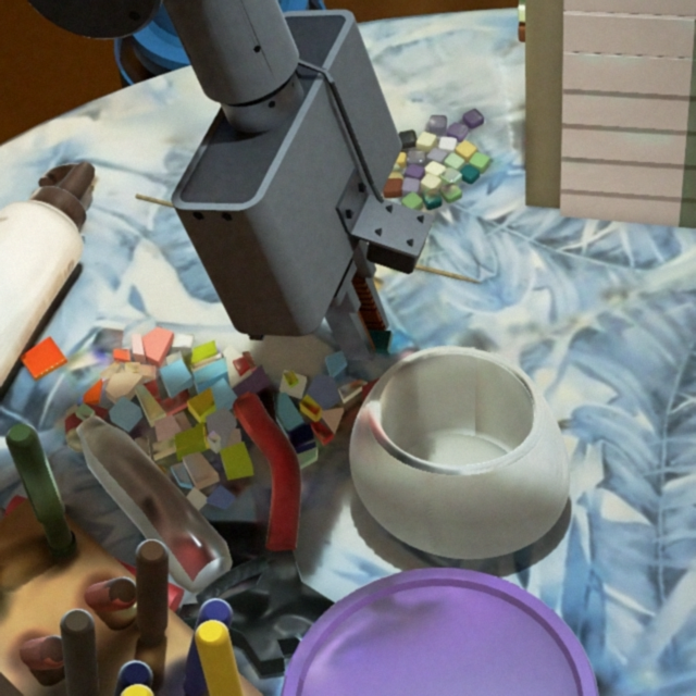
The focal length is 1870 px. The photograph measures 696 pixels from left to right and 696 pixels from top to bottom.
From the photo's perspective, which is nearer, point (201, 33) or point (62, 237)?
point (201, 33)

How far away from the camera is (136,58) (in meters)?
1.40

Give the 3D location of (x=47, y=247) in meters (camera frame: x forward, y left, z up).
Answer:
(1.106, 0.178, 0.060)

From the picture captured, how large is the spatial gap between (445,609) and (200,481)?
0.19m

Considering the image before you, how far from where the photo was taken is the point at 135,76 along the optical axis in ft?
4.55

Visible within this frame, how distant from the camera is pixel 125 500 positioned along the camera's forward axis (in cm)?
101.8

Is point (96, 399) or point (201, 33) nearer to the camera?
point (201, 33)

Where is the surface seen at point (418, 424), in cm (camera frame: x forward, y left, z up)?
(102.8, -3.9, -4.2)

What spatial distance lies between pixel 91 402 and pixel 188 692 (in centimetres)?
24.5

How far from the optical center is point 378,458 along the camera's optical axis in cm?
96.1

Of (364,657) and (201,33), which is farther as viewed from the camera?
(364,657)

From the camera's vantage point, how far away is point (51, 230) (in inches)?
43.72

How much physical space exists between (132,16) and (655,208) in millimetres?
499

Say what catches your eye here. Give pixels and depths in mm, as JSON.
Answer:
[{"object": "red handled tile nippers", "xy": [262, 635], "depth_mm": 970}, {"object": "yellow rod", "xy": [220, 678], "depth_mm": 821}, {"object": "white ceramic cup", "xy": [426, 479], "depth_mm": 949}]

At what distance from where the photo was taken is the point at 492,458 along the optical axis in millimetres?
1029

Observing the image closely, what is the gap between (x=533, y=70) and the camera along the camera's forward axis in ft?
3.52

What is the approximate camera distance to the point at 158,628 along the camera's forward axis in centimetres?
89.3

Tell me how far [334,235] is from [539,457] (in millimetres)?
171
